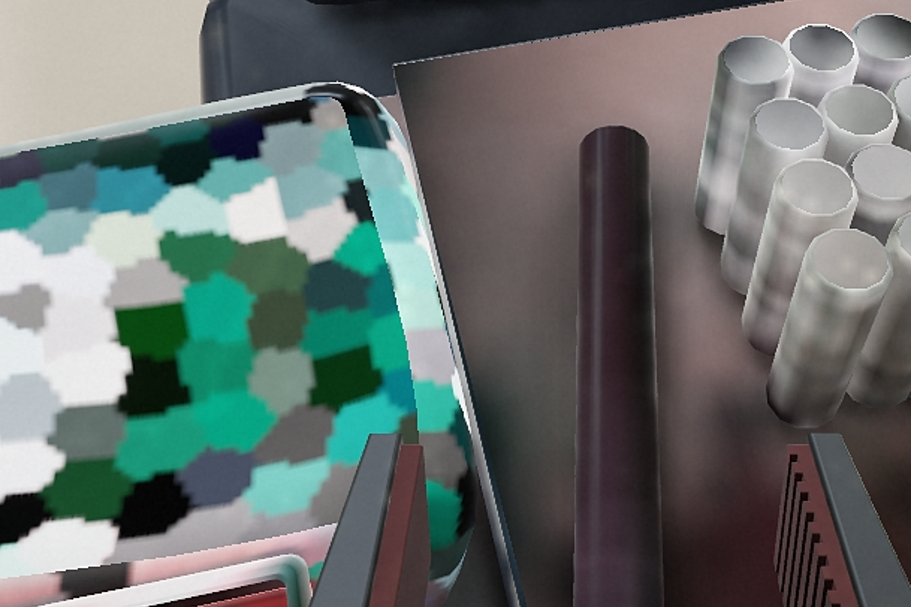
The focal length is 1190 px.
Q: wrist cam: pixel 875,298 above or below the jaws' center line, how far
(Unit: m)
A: up: 0.006
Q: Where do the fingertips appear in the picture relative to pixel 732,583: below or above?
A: Above
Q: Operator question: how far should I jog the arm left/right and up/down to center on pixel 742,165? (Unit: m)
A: right: 0.031 / up: 0.015
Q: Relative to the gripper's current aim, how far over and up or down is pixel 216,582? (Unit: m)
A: left: 0.066 / down: 0.036
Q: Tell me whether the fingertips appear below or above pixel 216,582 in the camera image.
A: Above
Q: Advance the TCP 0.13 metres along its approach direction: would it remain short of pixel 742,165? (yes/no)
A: No
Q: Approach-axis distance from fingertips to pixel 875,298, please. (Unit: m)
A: 0.049
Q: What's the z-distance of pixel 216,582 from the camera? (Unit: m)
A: 0.207
